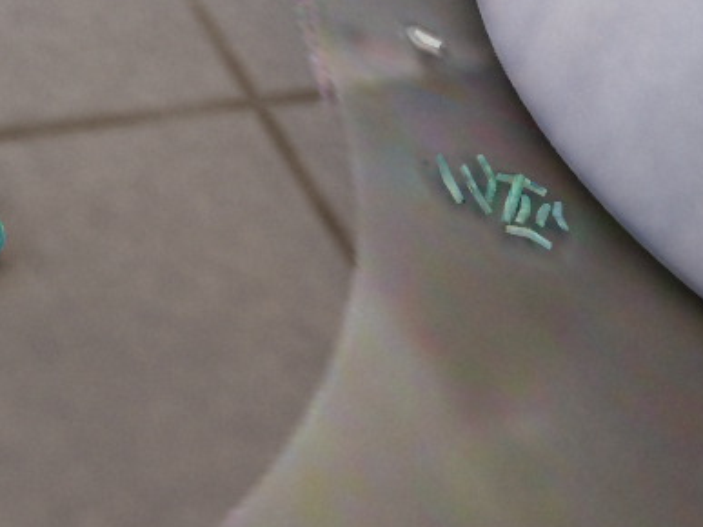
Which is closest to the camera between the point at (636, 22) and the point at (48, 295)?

the point at (48, 295)

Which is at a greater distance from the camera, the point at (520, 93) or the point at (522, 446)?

the point at (520, 93)

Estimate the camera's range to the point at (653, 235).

0.205 m

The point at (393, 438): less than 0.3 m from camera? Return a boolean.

true

